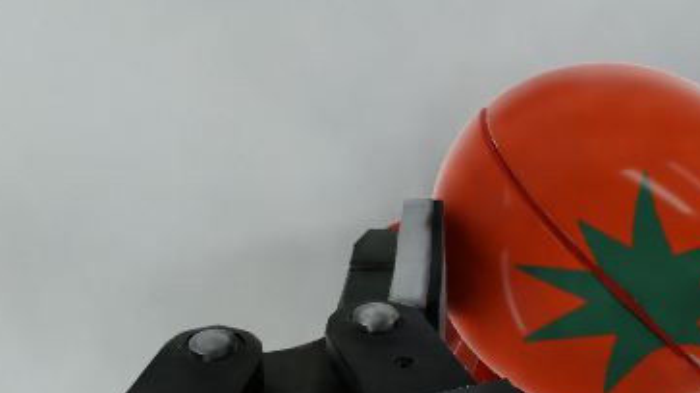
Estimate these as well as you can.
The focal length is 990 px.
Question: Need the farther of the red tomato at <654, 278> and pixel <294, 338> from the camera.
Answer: Pixel <294, 338>

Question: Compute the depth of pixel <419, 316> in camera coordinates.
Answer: Around 120 mm

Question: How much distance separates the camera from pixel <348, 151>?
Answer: Around 302 mm

